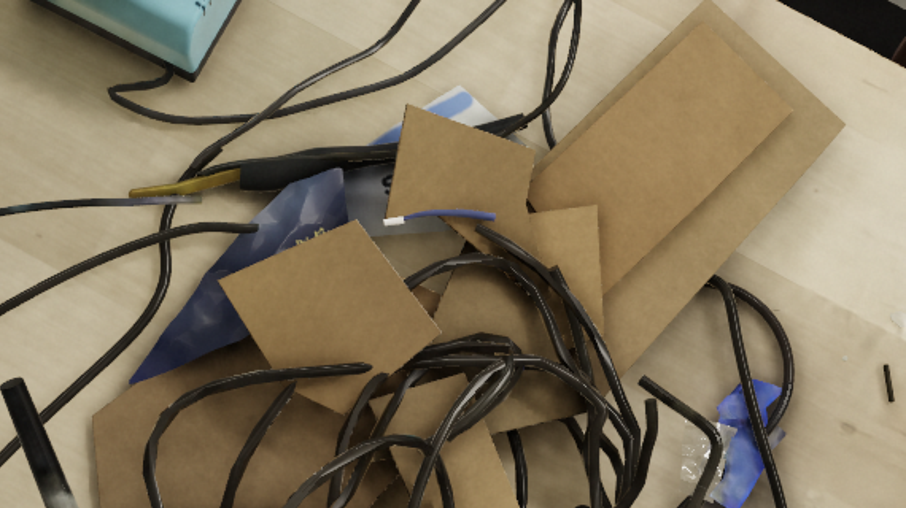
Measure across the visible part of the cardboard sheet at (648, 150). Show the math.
Real size ≈ 6.8 cm
Opposite edges: (608, 109), (699, 204)
Apparent size = √((699 - 608)² + (204 - 109)²) = 132 px
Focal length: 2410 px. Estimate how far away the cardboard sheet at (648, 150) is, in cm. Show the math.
Depth = focal length × real size / apparent size = 2410 × 6.8 / 132 = 124.2 cm
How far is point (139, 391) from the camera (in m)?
1.23
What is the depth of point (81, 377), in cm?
122.5
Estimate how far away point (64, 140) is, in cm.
127.0
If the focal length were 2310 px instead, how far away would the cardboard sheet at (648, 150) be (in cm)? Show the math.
Depth = focal length × real size / apparent size = 2310 × 6.8 / 132 = 119.0 cm
